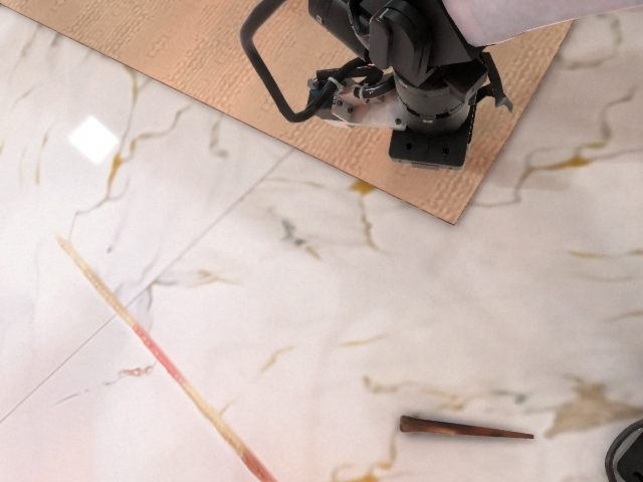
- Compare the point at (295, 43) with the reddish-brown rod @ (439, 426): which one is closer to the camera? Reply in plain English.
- Going with the reddish-brown rod @ (439, 426).
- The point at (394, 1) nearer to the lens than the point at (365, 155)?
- Yes.
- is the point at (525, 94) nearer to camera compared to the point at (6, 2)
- Yes.
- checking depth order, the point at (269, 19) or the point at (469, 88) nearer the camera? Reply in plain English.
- The point at (469, 88), I think.
